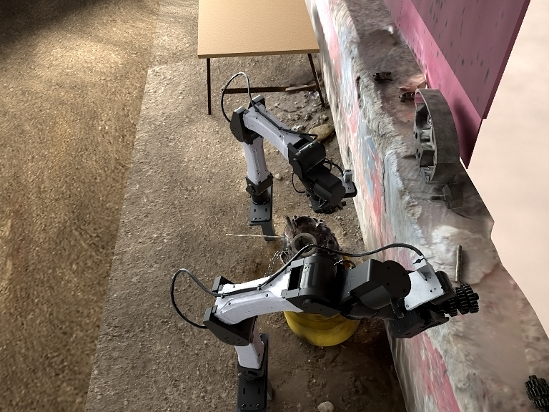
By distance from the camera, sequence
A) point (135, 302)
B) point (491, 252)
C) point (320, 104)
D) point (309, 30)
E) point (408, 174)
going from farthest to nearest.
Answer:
point (320, 104), point (309, 30), point (135, 302), point (408, 174), point (491, 252)

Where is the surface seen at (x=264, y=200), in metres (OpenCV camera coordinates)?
(-0.037, -0.019, 1.456)

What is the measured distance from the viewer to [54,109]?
2.413 m

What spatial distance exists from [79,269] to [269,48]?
127.2cm

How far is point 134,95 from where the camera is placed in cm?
240.5

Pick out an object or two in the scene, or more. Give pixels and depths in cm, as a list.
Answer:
- crankcase (436, 121): 94.9 cm

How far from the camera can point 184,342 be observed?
4.791ft

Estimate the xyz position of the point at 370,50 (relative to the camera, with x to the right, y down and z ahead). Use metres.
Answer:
(0.320, -0.517, 1.365)

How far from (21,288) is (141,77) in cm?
141.3

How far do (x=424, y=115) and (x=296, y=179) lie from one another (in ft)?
2.792

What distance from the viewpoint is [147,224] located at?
5.927ft

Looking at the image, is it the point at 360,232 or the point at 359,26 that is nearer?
the point at 359,26

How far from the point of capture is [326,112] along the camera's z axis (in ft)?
6.812

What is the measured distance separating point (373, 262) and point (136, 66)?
2.447 m

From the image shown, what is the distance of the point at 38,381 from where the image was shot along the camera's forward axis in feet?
4.719

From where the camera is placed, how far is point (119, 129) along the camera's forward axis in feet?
7.326

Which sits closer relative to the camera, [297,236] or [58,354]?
[297,236]

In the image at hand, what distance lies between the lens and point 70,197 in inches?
77.38
